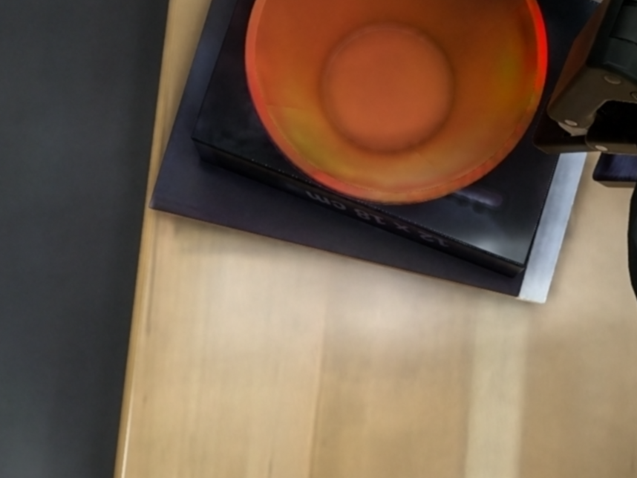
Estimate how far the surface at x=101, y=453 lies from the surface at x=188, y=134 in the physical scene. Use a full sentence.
The 3D distance between the surface at x=188, y=134 and the surface at x=101, y=453 comes to 111.6 cm.

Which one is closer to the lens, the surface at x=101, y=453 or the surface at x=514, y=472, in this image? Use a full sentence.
Measured from the camera, the closer of the surface at x=101, y=453 and the surface at x=514, y=472 is the surface at x=514, y=472.

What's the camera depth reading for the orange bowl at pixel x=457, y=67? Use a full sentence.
The camera sees the orange bowl at pixel x=457, y=67 at a depth of 41.2 cm.

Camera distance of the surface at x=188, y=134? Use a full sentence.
The z-distance from the camera to the surface at x=188, y=134 is 45.3 cm.

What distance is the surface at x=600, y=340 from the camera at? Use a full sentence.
The surface at x=600, y=340 appears at a camera distance of 46.4 cm.

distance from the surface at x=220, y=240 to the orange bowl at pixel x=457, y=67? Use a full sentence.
A straight line from the surface at x=220, y=240 to the orange bowl at pixel x=457, y=67 would be 14.8 cm long.

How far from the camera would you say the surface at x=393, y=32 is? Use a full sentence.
The distance between the lens and the surface at x=393, y=32 is 41.9 cm.

